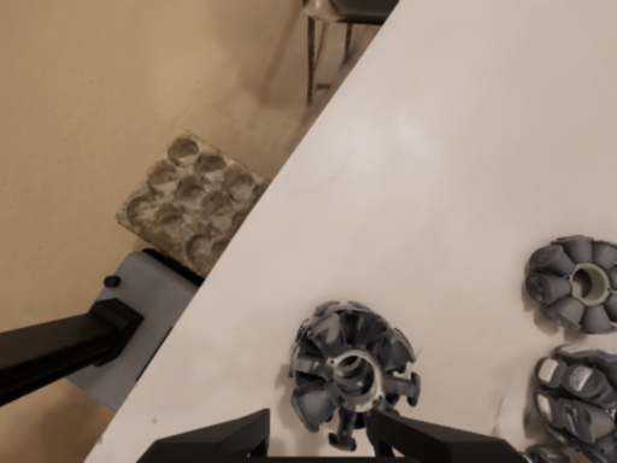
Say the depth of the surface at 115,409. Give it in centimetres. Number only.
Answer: 84
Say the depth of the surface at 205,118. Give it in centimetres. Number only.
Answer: 117
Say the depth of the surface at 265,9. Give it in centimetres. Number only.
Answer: 124
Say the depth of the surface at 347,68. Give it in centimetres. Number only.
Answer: 121
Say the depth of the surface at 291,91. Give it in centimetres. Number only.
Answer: 119
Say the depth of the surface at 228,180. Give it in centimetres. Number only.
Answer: 88
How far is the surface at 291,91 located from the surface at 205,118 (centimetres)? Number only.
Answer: 41
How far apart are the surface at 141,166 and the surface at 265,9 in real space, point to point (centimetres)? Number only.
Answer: 95
